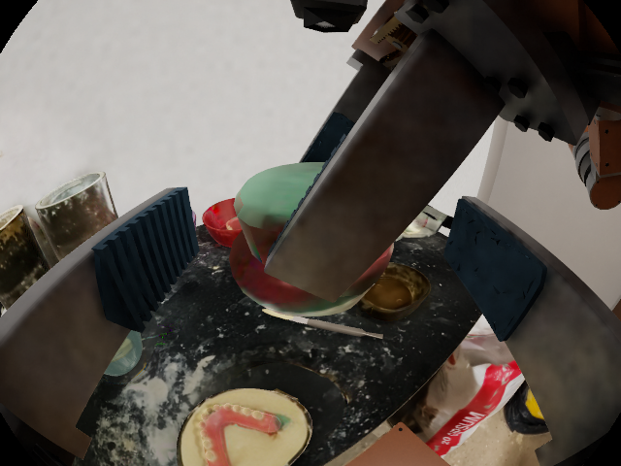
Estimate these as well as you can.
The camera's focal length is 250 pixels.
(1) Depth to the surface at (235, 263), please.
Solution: I'd estimate 10.3 cm.
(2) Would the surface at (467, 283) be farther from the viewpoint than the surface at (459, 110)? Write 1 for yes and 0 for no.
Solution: 1
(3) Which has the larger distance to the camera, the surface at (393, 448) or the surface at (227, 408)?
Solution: The more distant is the surface at (393, 448).
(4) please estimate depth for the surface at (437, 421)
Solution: Depth: 49.9 cm.
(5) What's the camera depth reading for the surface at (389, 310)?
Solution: Around 23.6 cm.
